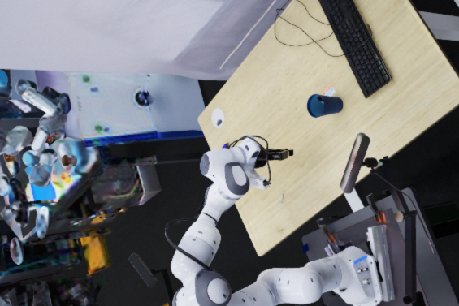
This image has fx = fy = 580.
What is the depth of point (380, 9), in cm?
201.0
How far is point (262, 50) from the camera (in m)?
2.474
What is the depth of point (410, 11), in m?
1.923
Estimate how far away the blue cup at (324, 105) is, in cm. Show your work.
True span ≈ 13.4 cm
Edges: (307, 105), (342, 105)
Span in pixels = 342 − 307 = 35 px
Depth = focal length × true span / span in pixels = 580 × 13.4 / 35 = 222.1 cm
